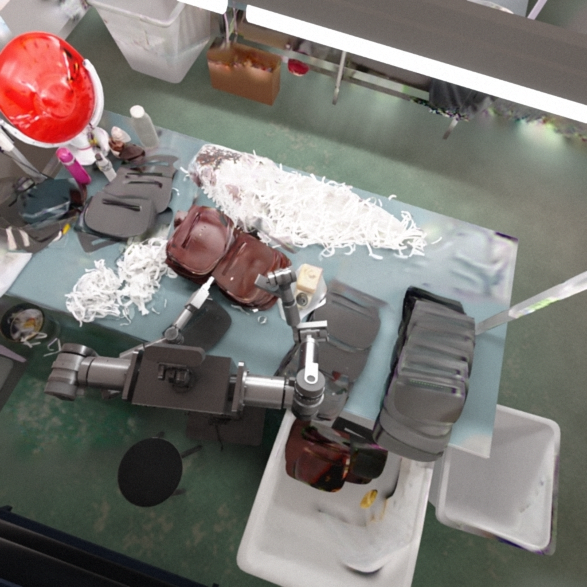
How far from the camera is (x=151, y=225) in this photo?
6.309ft

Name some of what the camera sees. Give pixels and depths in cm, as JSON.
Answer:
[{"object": "reddish-brown panel", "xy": [259, 259], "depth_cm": 183.6}, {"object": "stool", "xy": [156, 476], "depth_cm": 184.6}]

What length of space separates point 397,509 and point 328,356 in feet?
2.710

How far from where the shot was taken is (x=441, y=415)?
162.1 cm

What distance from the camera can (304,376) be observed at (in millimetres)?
1181

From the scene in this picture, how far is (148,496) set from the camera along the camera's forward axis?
1817mm

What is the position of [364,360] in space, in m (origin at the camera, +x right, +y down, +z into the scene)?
(0.342, 0.325, 1.773)

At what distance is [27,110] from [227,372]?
1.602 m

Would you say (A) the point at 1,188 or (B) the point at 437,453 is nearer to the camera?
(B) the point at 437,453

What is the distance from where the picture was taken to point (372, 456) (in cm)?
185.2

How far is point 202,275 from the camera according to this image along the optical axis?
1.753m

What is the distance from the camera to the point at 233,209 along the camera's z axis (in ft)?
6.408

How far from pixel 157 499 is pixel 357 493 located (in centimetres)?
105.9

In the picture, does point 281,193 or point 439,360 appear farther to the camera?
point 281,193

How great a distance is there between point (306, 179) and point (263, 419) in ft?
4.963

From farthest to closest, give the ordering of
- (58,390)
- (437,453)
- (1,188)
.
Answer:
(1,188) → (437,453) → (58,390)

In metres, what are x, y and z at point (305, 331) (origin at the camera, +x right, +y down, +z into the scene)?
(0.049, 0.156, 1.528)

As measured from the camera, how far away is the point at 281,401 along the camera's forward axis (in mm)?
1173
